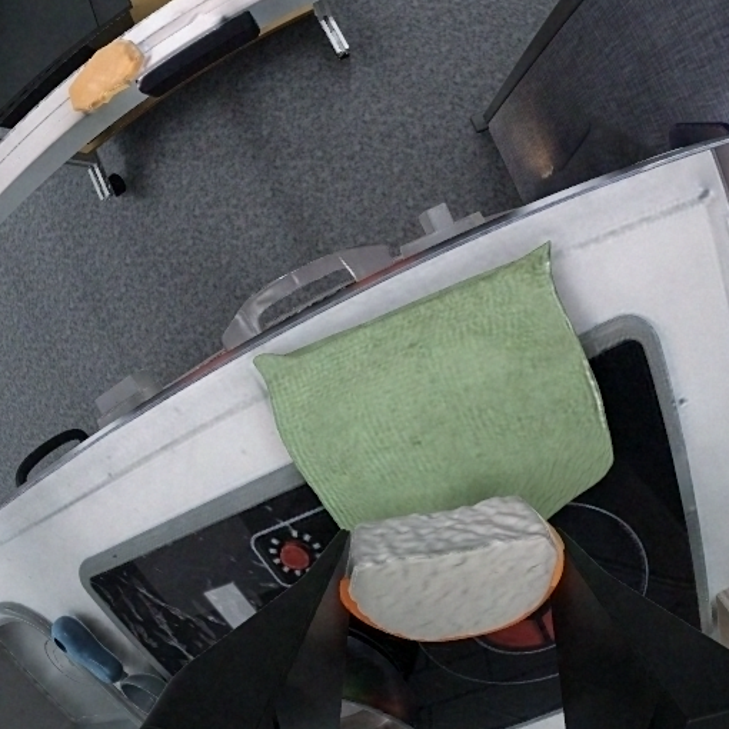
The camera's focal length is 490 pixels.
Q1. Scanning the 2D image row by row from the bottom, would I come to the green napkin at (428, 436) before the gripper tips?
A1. no

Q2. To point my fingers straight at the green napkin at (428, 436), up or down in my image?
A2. up

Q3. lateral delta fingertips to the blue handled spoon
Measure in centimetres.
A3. 18.1 left

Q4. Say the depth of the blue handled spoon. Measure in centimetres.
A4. 19.8

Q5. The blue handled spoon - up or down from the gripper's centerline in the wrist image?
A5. down

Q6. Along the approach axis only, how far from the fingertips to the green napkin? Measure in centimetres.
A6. 3.1

